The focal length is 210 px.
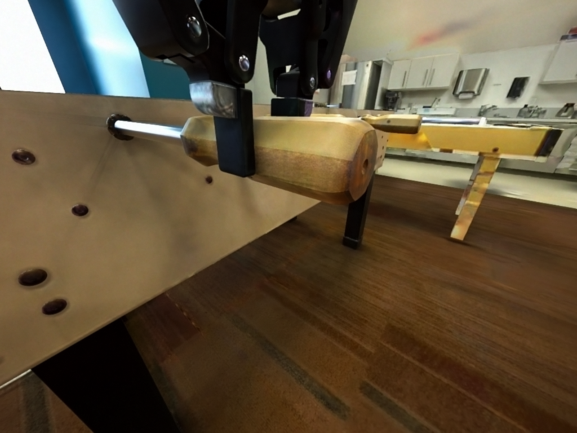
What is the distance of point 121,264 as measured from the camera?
29.1 cm

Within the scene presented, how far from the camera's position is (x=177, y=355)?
787 mm

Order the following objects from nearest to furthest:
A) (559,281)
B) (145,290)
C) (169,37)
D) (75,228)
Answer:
1. (169,37)
2. (75,228)
3. (145,290)
4. (559,281)

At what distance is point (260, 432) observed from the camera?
0.60 metres

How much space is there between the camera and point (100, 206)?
25.4 cm

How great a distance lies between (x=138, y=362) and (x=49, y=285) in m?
0.25

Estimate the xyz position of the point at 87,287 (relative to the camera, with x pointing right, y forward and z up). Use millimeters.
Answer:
(-263, 268, -93)

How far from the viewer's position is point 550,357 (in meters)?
0.79

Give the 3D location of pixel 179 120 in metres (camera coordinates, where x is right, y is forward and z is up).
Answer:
(-0.157, 0.296, 0.139)

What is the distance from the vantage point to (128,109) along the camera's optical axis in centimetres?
24.8

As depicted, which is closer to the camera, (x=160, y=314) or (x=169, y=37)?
(x=169, y=37)

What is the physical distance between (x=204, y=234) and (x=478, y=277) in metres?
1.50

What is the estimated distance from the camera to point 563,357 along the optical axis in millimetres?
791

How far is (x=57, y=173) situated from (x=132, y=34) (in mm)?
246

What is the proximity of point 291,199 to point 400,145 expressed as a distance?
1341 millimetres

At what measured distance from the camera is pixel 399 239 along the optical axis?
4.998 feet

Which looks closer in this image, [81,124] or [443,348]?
[81,124]
